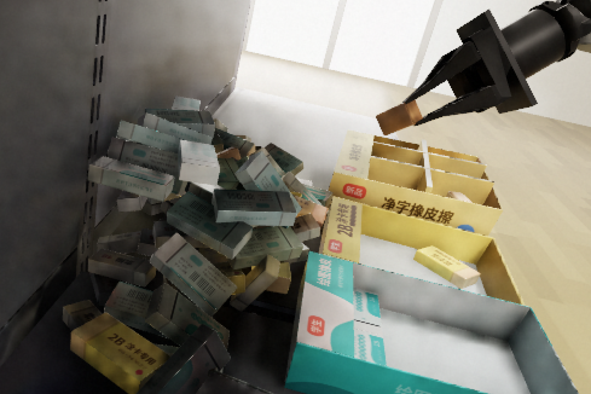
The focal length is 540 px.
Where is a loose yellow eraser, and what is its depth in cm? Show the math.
Pixel: (110, 334)
Opposite edges: (100, 372), (131, 330)
Span in pixels = sqrt((131 - 100)**2 + (372 - 330)**2) = 52 px
Physical span ~ 2.8 cm
Depth = focal length * physical span / span in pixels = 540 * 2.8 / 52 = 29.1 cm
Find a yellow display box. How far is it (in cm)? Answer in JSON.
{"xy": [482, 221], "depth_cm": 50.2}
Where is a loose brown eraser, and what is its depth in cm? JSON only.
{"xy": [397, 114], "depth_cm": 56.3}
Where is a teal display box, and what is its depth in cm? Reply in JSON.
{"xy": [481, 347], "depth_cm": 39.3}
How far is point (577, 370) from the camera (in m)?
1.295
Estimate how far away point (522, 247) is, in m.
1.917
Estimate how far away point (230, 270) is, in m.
0.369
